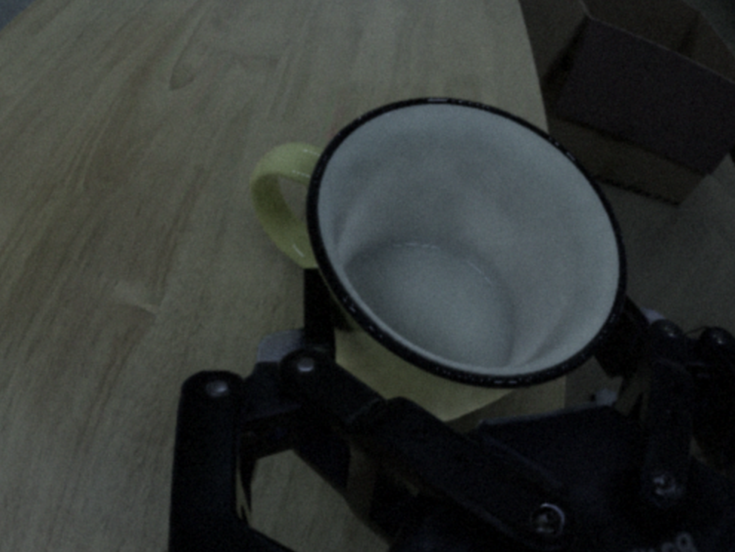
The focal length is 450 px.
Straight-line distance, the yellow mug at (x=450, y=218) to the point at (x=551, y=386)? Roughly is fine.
Roughly 0.09 metres
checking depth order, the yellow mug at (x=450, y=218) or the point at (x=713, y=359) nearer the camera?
The point at (x=713, y=359)
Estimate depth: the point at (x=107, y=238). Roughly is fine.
Roughly 0.20 metres
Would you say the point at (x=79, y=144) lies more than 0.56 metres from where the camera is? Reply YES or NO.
NO
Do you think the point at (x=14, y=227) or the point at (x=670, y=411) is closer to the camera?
The point at (x=670, y=411)
